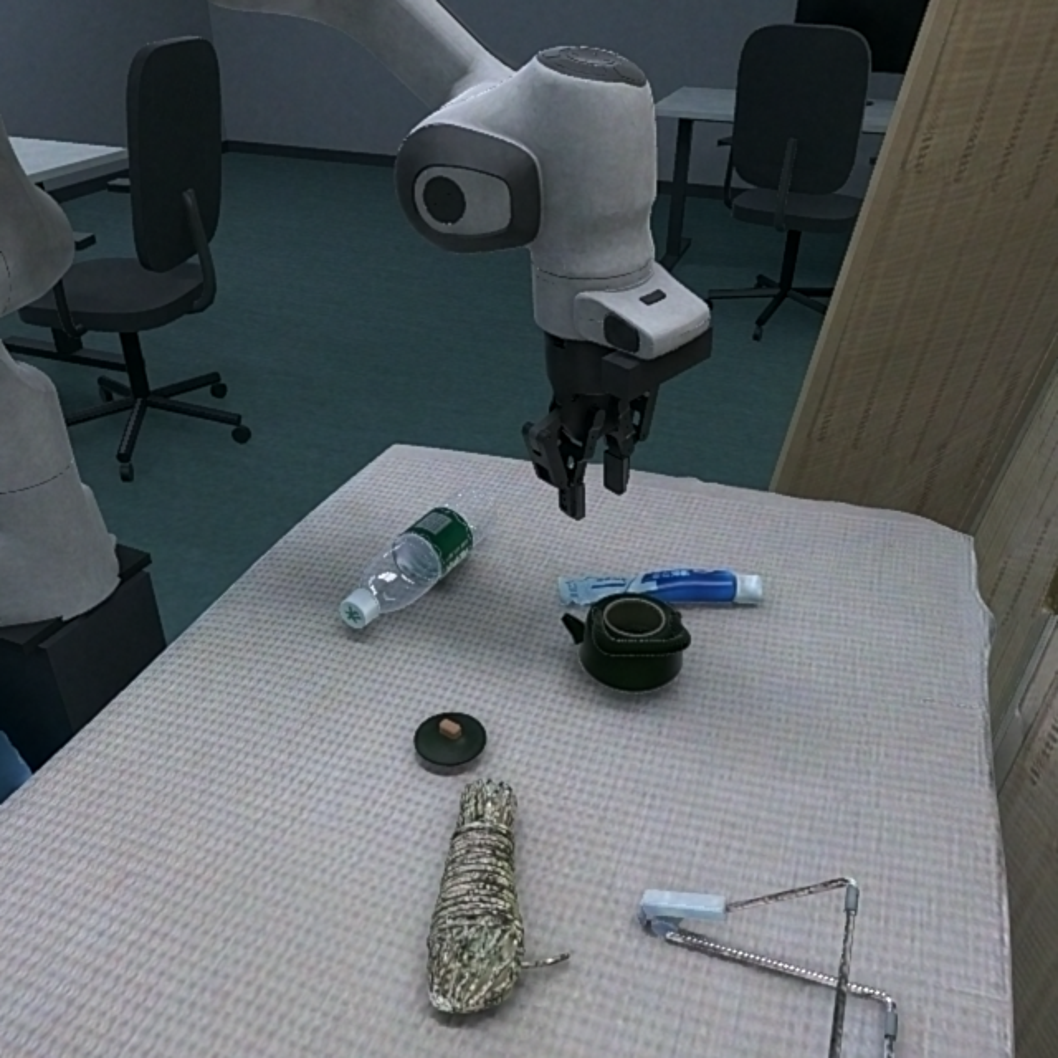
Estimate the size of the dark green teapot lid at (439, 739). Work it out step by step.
Real span: about 6.2 cm
Edge pixels: (413, 739), (487, 739)
Span in the image = 487 - 413 = 74 px
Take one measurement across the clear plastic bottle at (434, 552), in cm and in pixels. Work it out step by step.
Real span: about 6.2 cm
Edge pixels: (410, 525), (449, 570)
Span in the image = sqrt((449 - 410)^2 + (570 - 525)^2) = 60 px
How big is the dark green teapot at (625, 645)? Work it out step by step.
Real span: about 10.0 cm
Edge pixels: (582, 664), (680, 621)
Span in the image = sqrt((680 - 582)^2 + (664 - 621)^2) = 107 px
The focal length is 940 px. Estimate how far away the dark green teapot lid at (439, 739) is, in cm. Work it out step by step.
Distance from the camera = focal length * real span / span in the image = 940 * 6.2 / 74 = 78.8 cm
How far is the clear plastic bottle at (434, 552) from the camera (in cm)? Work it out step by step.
Distance from the camera = focal length * real span / span in the image = 940 * 6.2 / 60 = 97.1 cm
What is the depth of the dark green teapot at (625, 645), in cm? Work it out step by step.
Distance from the camera = focal length * real span / span in the image = 940 * 10.0 / 107 = 87.9 cm
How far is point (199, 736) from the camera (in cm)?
80.1
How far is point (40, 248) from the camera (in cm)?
82.2
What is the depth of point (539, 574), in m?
1.015
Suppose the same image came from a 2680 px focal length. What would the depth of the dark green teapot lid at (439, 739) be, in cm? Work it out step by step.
Distance from the camera = focal length * real span / span in the image = 2680 * 6.2 / 74 = 224.5 cm
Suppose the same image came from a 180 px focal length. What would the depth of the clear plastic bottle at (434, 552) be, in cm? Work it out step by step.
Distance from the camera = focal length * real span / span in the image = 180 * 6.2 / 60 = 18.6 cm
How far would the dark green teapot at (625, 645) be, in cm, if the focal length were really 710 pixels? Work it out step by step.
Distance from the camera = focal length * real span / span in the image = 710 * 10.0 / 107 = 66.4 cm
